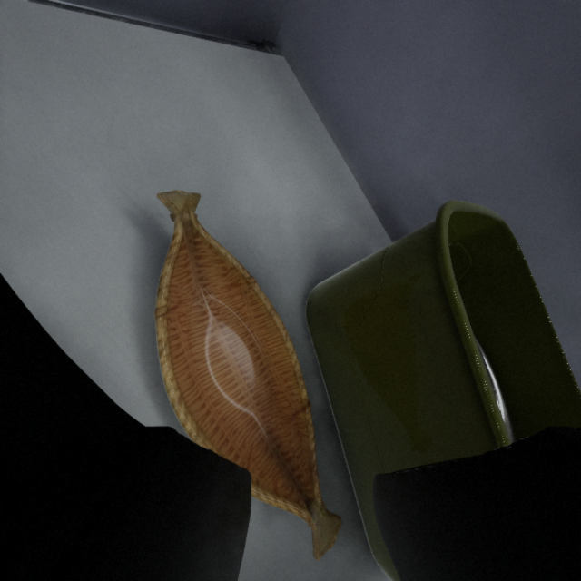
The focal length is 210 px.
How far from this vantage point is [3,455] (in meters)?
0.012

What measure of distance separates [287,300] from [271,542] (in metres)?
0.222

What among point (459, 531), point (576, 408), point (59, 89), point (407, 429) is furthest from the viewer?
point (576, 408)

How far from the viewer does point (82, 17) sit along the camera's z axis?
8.09 inches

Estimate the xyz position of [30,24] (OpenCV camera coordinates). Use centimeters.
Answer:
(-22.8, -23.3, 18.1)

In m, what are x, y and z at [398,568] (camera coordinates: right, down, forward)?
(0.027, 0.070, 0.052)

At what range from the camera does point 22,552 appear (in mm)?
13

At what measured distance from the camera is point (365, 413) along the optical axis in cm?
19.2

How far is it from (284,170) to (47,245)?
0.275 meters

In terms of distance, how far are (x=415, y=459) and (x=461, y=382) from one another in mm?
81

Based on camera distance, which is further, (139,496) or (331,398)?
(331,398)

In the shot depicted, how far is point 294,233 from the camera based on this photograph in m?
0.289

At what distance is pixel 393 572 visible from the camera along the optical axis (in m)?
0.197

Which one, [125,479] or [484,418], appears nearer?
[125,479]

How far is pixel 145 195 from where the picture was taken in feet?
0.645

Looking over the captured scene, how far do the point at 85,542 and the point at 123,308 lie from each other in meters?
0.192

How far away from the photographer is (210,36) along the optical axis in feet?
1.078
